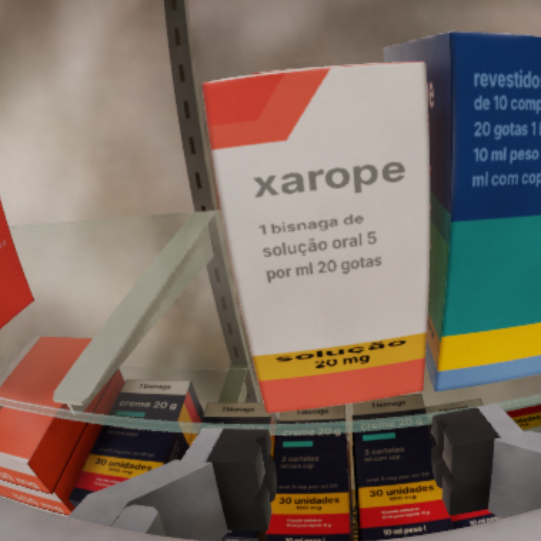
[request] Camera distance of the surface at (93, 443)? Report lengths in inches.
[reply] 10 in.
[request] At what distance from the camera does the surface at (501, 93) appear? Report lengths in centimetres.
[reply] 9 cm.
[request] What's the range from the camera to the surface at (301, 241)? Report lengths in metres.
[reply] 0.12 m.
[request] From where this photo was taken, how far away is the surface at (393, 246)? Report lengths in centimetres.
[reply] 12 cm.
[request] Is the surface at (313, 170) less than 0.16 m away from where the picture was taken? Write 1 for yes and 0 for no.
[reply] 1
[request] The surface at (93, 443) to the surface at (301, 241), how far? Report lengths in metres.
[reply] 0.22 m.
